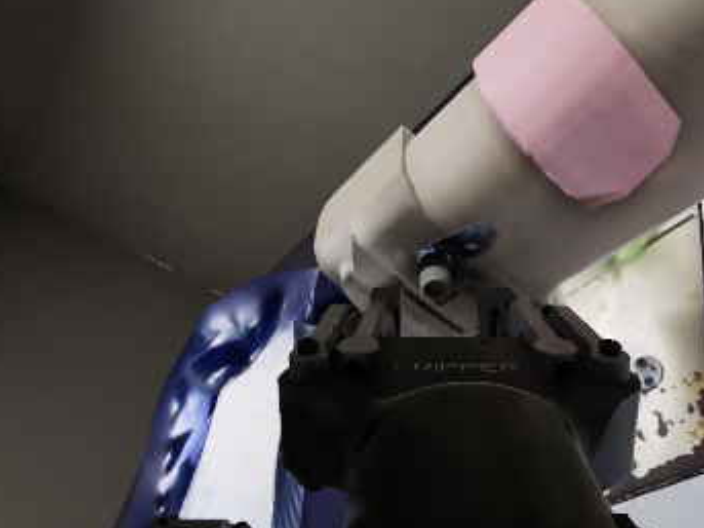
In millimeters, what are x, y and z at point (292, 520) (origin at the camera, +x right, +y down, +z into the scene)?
(-66, 304, 592)

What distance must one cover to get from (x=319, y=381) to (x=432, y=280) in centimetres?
11.0

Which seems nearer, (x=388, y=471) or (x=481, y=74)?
(x=388, y=471)

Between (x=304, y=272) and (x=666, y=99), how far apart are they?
92.3 cm

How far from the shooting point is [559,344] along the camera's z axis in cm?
11.9

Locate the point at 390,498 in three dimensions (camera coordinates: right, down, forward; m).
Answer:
(0.006, 0.034, 0.071)

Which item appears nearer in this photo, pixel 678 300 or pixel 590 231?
pixel 590 231

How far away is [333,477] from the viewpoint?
0.11 meters

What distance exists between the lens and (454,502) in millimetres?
63

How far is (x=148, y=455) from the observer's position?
3.896 feet

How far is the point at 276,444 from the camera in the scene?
0.66m

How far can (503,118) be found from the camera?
0.593ft

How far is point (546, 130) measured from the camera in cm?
17.4

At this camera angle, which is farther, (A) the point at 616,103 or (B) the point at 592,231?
(B) the point at 592,231

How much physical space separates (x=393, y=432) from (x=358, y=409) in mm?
23

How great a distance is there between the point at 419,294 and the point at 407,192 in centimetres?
6.9

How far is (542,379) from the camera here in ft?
0.38
